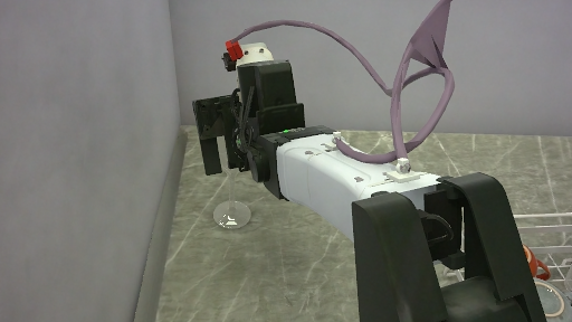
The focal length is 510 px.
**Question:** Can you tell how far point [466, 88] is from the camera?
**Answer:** 1.056 m

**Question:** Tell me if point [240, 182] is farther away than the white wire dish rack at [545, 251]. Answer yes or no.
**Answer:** Yes

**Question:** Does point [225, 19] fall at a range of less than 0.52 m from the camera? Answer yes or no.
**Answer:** No

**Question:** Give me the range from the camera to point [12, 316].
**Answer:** 0.354 m

